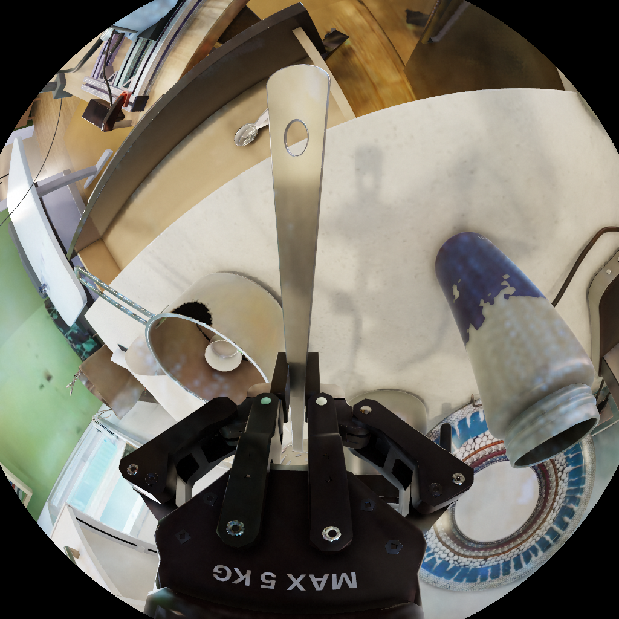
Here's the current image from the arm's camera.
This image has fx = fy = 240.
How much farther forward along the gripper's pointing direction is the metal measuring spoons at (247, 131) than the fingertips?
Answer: 10.8 in
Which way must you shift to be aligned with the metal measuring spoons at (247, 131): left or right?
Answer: Left
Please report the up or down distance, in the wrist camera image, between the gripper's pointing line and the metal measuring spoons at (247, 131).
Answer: 9.2 in up
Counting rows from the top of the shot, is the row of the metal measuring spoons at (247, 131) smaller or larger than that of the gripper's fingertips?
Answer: Smaller
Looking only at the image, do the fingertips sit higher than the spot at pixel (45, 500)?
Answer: Yes
